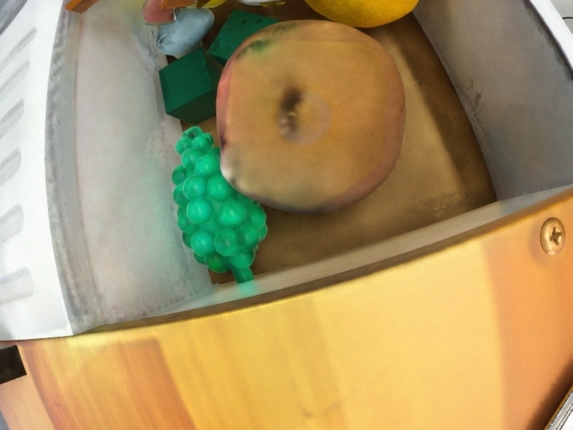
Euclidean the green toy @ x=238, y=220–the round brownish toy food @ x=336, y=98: 0.061 metres
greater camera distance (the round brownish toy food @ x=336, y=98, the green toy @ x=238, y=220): the green toy
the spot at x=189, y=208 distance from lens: 0.117 metres
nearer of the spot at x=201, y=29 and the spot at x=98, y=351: the spot at x=98, y=351
